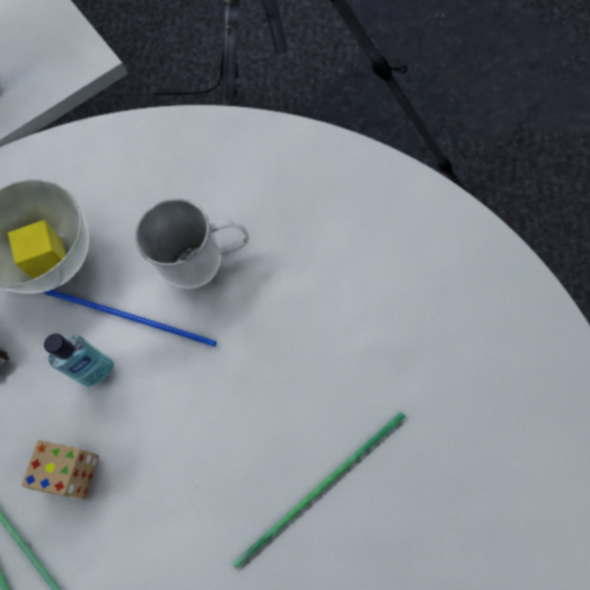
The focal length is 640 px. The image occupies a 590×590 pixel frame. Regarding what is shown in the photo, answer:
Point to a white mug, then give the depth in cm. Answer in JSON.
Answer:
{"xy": [178, 232], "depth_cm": 85.8}

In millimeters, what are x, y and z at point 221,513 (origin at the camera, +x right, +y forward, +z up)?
(-85, 740, -254)

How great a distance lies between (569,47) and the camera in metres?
1.829

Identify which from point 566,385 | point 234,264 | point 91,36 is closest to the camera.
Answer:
point 566,385

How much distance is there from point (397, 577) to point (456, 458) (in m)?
0.148

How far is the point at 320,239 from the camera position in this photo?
33.96 inches

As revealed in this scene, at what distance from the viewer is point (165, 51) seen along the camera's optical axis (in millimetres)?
2012

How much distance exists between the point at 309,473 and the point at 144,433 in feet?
0.685

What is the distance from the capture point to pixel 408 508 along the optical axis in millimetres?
713

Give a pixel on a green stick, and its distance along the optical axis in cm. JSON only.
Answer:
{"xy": [316, 490], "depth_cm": 72.8}

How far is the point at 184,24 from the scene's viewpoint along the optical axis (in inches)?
80.48

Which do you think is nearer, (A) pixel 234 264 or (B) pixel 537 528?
(B) pixel 537 528

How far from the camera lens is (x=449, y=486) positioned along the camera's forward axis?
2.350 ft

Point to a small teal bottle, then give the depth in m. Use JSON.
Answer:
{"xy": [77, 366], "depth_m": 0.762}

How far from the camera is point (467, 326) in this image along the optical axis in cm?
78.8

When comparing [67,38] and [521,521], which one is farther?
[67,38]

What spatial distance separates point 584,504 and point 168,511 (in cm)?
47.6

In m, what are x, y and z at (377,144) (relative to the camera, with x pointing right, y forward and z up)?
(0.116, 0.909, 0.208)

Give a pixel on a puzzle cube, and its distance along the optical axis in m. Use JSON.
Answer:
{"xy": [47, 475], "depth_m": 0.731}

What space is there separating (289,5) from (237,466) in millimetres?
1662

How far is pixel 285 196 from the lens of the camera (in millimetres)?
895
